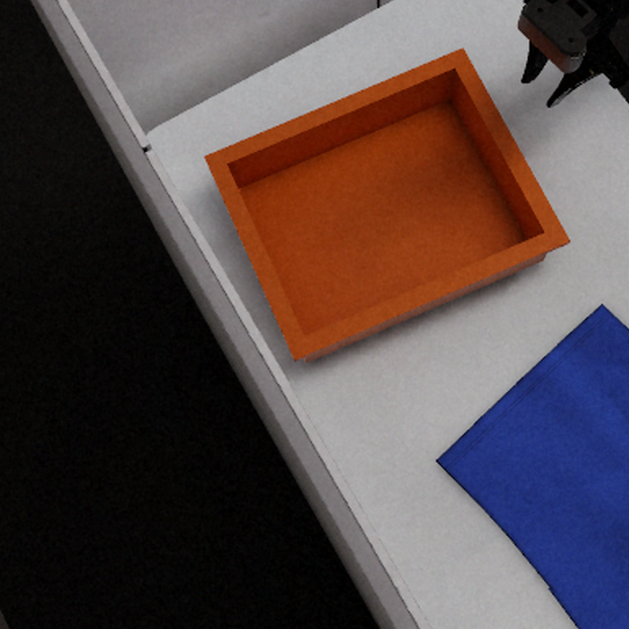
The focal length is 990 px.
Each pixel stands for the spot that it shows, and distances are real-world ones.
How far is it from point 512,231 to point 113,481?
3.350 feet

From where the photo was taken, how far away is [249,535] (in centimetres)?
186.9

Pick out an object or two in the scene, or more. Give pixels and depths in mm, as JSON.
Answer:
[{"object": "tub", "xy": [433, 188], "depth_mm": 1278}]

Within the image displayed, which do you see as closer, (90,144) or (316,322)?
(316,322)

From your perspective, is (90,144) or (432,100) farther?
(90,144)

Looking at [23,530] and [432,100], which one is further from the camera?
[23,530]

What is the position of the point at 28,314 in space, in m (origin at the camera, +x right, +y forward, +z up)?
(-0.591, 2.045, 0.000)

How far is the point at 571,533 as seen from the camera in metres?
1.13

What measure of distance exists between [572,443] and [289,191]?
475mm

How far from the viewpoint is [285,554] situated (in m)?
1.85

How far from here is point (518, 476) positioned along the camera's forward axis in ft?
3.78

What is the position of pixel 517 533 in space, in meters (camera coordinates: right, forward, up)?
(0.233, 1.131, -0.252)

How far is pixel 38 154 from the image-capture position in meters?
2.16

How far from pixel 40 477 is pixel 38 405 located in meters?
0.15

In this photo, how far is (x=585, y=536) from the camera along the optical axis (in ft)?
3.69

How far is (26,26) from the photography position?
89.38 inches

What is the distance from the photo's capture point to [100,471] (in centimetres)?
192.8

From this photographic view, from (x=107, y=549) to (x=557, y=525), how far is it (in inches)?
40.56
